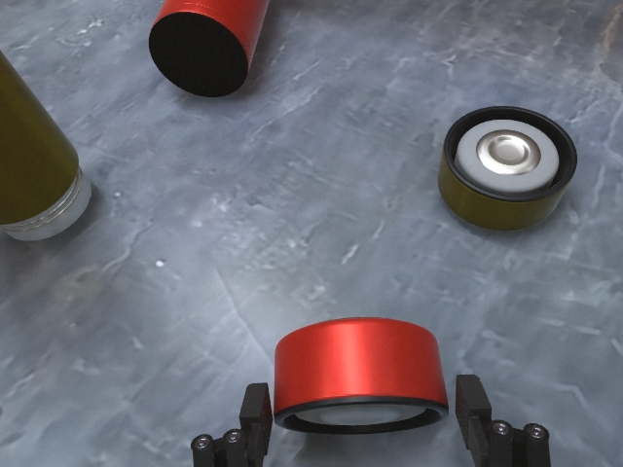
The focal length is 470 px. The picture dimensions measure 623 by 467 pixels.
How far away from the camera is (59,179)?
0.830 ft

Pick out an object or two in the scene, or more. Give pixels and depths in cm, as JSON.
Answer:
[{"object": "olive-yellow thermos lid", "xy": [528, 152], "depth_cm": 24.1}, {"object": "red thermos lid", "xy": [337, 377], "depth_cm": 15.5}]

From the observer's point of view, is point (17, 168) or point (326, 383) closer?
point (326, 383)

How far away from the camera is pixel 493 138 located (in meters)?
0.248

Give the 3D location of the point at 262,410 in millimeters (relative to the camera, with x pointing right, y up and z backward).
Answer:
(-17, -62, -166)

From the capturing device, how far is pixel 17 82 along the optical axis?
22.3 centimetres

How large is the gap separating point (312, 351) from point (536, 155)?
160 millimetres

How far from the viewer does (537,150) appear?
241mm

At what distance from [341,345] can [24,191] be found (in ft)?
0.606

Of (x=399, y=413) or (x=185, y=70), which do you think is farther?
(x=185, y=70)

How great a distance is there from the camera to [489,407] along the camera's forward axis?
0.157 meters

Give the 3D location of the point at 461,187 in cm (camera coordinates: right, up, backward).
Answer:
(7.6, 2.3, -23.8)

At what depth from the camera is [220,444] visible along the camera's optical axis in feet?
0.512

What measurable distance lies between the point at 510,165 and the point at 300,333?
14.3cm

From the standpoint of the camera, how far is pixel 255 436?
6.22 inches

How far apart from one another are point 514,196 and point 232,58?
7.62 inches

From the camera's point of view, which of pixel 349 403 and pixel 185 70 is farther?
pixel 185 70

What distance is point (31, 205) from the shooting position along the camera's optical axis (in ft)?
0.809
